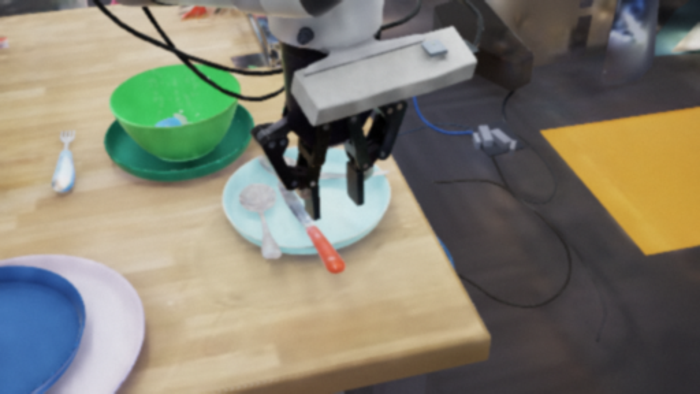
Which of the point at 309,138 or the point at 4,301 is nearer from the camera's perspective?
the point at 309,138

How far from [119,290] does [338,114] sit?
34.1 cm

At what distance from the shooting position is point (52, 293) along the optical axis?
2.440 feet

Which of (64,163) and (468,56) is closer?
(468,56)

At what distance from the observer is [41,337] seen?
27.57 inches

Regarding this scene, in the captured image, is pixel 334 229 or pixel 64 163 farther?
pixel 64 163

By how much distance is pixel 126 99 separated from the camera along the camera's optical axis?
950mm

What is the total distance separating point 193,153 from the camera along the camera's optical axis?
91.5 cm

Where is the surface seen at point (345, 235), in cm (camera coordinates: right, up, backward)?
(-0.5, -4.2, -81.2)

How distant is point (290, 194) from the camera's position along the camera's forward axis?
86.2 centimetres

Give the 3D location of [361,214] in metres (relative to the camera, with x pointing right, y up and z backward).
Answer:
(0.013, -0.019, -0.842)

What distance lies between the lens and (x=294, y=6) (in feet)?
1.477

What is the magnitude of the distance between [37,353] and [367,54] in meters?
0.407

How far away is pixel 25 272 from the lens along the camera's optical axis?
0.749 metres

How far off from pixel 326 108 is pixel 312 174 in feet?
0.493

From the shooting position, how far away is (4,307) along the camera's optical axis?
0.731 meters

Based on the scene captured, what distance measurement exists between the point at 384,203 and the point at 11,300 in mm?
393
